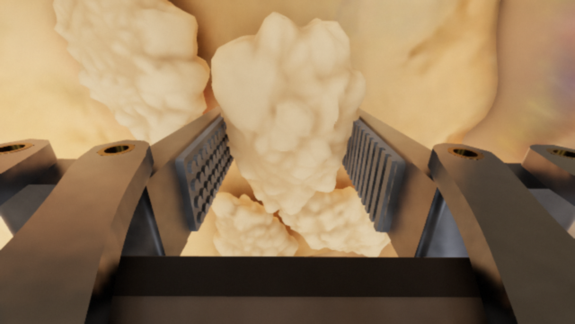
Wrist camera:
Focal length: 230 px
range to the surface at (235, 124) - 3.2 inches.
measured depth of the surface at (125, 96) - 4.3 inches.
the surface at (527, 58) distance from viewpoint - 4.3 inches.
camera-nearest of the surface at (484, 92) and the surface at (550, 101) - The surface at (550, 101).
